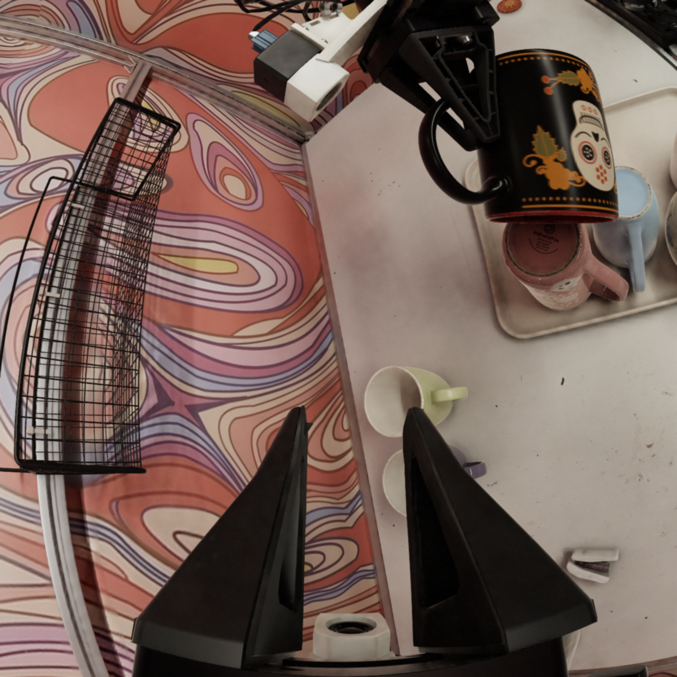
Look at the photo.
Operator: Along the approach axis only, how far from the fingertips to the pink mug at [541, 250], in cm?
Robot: The axial distance from the jaws to the pink mug at [541, 250] is 19.1 centimeters.
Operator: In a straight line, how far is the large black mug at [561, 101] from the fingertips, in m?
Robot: The gap from the gripper tips to the large black mug at [561, 101] is around 0.214 meters.
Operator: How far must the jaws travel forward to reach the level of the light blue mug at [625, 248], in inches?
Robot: Ignoring sideways offset, the light blue mug at [625, 248] is ahead of the fingertips along the gripper's pointing direction by 7.2 inches.
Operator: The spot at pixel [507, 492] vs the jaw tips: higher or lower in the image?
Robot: In the image, the spot at pixel [507, 492] appears lower than the jaw tips.
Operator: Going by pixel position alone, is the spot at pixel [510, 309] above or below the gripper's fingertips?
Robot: The spot at pixel [510, 309] appears above the gripper's fingertips in the camera image.
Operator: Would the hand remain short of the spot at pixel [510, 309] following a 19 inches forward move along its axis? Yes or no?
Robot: no
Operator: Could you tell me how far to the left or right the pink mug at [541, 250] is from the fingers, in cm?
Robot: To be in line with the pink mug at [541, 250], the fingertips should slide 17.7 centimeters right.
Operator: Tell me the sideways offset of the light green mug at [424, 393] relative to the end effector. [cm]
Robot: The arm's lateral step to align the jaws with the light green mug at [424, 393] is 8.7 centimeters right.
